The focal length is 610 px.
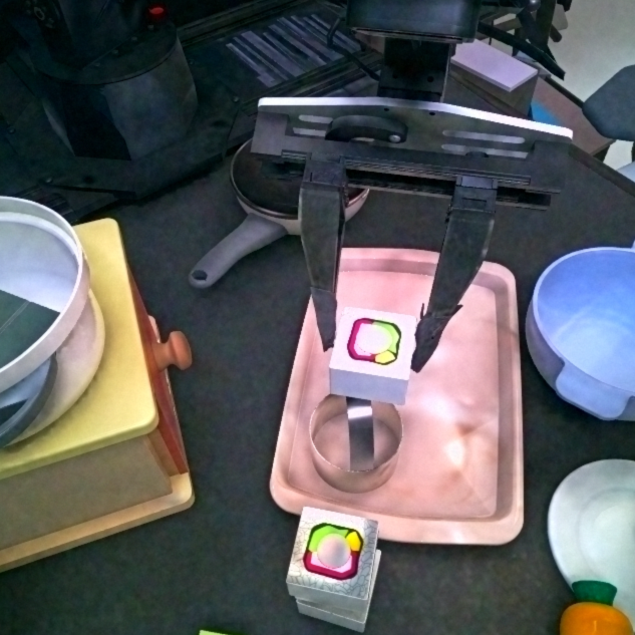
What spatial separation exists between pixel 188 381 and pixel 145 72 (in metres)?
0.256

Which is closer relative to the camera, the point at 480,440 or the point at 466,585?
the point at 466,585

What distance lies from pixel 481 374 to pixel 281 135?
8.64 inches

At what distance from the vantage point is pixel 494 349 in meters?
0.433

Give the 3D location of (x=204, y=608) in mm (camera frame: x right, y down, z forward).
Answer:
(-63, 160, 336)

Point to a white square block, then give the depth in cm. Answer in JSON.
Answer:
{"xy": [354, 621], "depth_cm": 31.0}

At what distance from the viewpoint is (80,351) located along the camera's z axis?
10.75 inches

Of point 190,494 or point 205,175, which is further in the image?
point 205,175

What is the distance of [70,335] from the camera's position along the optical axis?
0.263 metres

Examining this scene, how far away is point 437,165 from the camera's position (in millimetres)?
288

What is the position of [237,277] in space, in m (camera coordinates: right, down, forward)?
(-0.064, -0.032, 0.486)

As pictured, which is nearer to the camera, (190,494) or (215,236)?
(190,494)

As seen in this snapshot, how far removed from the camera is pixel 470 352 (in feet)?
1.416

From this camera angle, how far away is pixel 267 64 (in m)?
0.680

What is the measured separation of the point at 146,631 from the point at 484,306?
308mm

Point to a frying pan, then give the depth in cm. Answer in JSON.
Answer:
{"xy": [236, 243], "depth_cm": 45.5}

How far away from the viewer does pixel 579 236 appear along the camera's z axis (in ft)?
1.649

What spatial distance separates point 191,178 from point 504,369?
1.078 feet

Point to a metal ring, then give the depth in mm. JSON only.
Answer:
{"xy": [364, 459], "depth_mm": 337}

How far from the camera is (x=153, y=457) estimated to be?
327 mm
